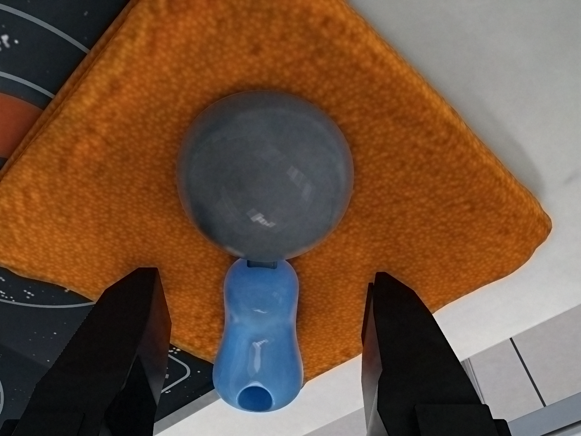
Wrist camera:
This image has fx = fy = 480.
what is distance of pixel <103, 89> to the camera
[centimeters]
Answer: Roughly 9.4 centimeters from the viewpoint.
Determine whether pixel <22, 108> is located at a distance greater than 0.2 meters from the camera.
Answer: No.
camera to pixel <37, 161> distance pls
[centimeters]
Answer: Approximately 10.6 centimeters.
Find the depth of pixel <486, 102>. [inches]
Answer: About 4.4 inches from the camera.
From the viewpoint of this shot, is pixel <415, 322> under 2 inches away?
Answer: No.
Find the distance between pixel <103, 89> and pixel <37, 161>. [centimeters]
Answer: Roughly 2.6 centimeters.
